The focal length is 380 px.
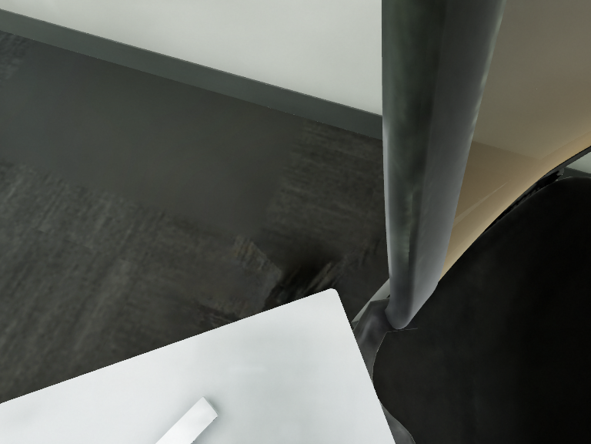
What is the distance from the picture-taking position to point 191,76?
3.778 ft

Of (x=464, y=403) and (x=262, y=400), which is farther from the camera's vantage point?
(x=464, y=403)

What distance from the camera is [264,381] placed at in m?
0.164

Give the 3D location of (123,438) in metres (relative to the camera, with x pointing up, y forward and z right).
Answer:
(-0.089, 0.155, -0.071)

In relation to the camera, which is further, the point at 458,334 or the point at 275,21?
the point at 275,21

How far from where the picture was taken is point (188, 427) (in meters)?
0.154

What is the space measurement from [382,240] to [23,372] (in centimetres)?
91.6

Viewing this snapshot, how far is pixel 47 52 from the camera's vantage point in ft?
4.064

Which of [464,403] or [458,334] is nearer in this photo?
[464,403]

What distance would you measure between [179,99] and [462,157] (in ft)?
3.871

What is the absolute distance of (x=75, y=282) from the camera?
0.945 m

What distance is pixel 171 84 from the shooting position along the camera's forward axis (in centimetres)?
119.3

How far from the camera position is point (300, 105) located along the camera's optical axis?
1.102 m

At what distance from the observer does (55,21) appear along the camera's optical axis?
3.748 feet

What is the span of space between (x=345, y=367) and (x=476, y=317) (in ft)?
1.228

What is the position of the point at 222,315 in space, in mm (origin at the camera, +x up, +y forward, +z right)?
(-228, 918, -178)

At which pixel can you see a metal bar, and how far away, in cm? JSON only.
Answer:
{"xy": [181, 435], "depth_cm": 15.3}

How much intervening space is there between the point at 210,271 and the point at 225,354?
2.678ft
